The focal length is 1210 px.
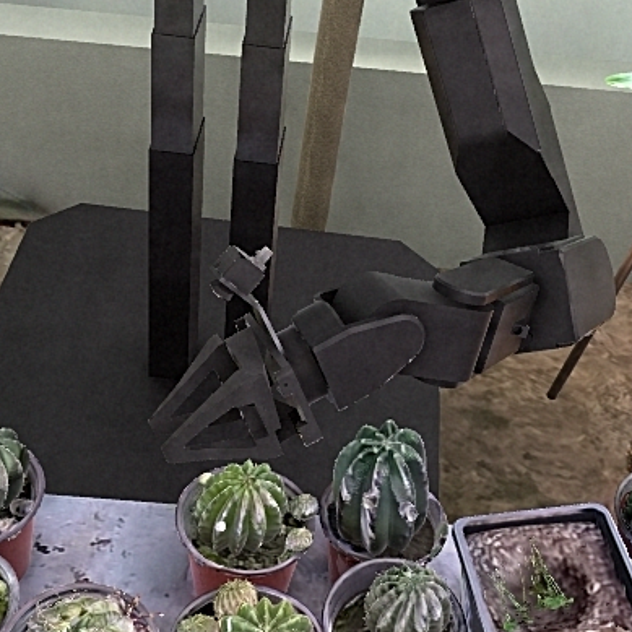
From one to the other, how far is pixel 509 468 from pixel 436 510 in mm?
773

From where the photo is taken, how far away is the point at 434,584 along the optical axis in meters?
0.96

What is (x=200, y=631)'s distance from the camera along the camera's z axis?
3.104ft

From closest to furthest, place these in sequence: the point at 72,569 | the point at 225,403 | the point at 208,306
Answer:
the point at 225,403 < the point at 72,569 < the point at 208,306

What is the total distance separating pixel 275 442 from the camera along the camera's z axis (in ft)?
2.79

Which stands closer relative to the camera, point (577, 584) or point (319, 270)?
point (577, 584)

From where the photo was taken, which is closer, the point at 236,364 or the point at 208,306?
the point at 236,364

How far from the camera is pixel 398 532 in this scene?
1030 mm

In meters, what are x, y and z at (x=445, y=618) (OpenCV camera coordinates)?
(0.102, 0.235, 0.964)

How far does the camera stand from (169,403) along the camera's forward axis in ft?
2.89

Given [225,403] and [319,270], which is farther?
[319,270]

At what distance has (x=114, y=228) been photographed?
5.834 feet

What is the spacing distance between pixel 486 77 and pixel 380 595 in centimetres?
44.2

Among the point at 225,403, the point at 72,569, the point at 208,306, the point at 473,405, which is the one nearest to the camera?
the point at 225,403

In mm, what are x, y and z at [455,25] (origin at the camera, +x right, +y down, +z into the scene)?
(121, -252, 1029)

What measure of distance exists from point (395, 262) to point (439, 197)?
1.077ft

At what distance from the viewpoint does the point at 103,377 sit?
155.4 cm

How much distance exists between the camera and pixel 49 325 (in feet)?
5.30

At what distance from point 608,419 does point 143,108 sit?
0.90m

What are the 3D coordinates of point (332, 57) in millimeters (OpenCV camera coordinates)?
(23, -378, 1744)

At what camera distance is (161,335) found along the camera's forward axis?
1512mm

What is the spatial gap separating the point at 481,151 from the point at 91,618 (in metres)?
0.51

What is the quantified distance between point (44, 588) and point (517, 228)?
53.6 cm
